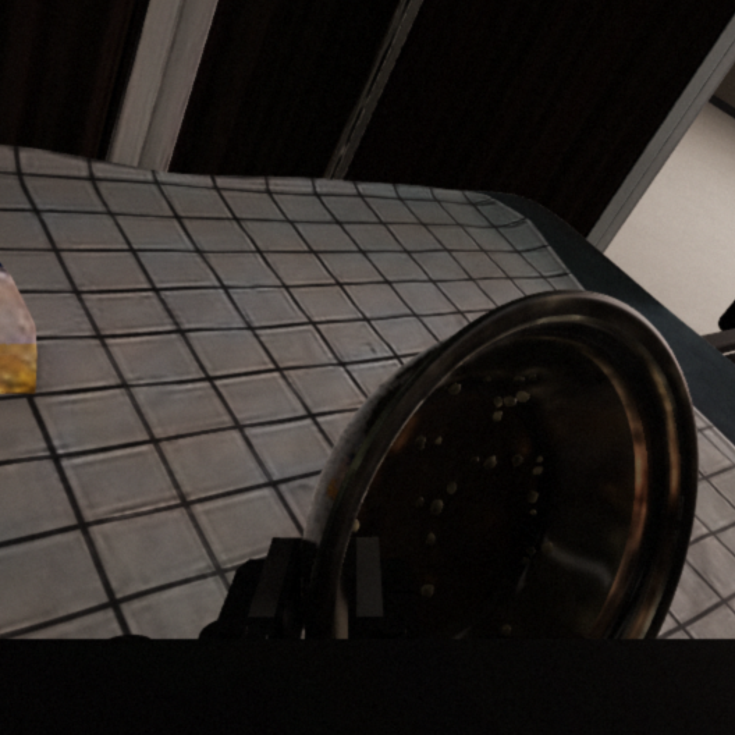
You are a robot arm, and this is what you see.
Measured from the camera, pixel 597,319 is 189 mm away.
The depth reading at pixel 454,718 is 19 mm.
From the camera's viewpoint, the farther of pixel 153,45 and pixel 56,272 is pixel 153,45.
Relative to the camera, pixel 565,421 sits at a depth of 229 mm.
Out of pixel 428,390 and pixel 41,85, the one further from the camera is pixel 41,85.
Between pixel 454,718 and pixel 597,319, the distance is 179 mm.
